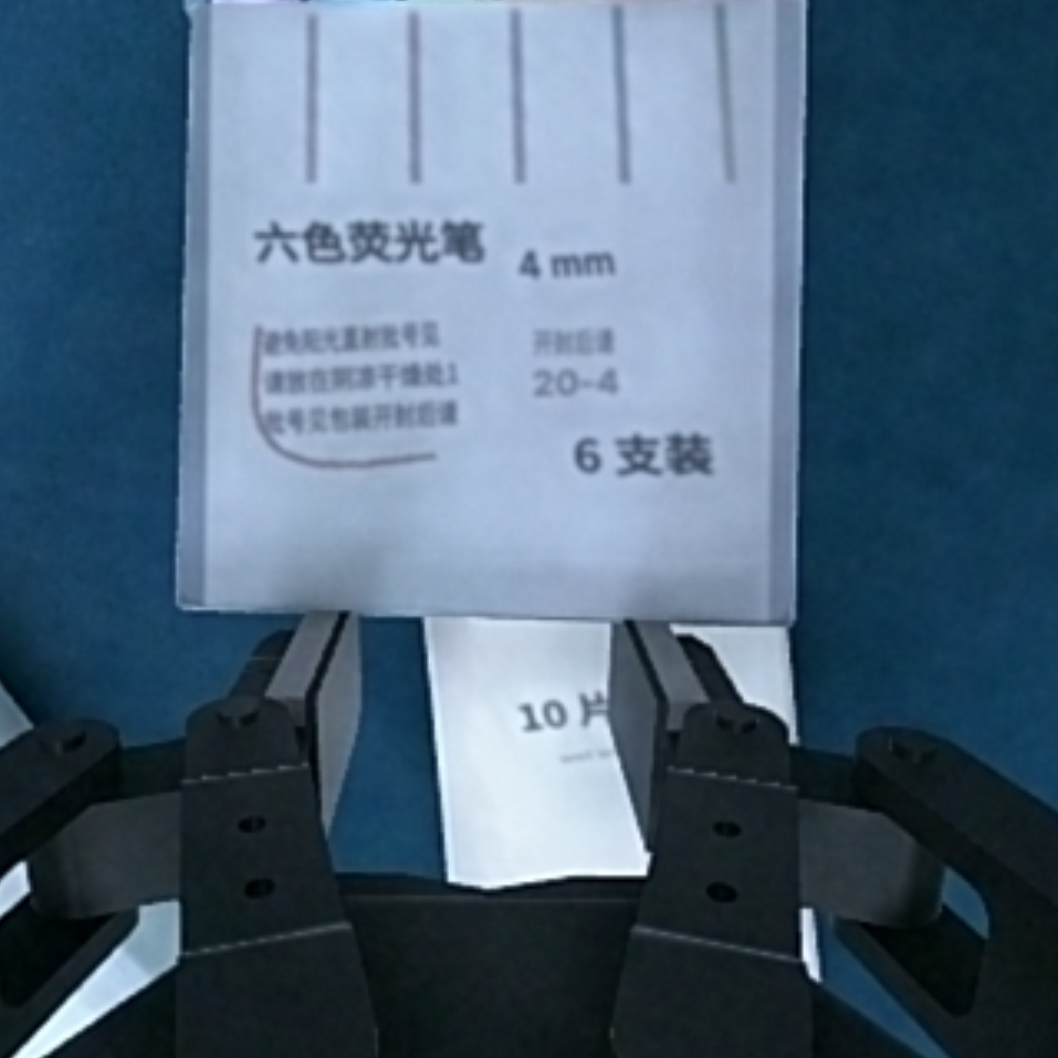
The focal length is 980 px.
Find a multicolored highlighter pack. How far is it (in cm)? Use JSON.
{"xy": [406, 266], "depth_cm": 14.9}
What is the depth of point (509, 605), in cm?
14.8
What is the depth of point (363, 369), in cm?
14.9
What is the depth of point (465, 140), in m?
0.149
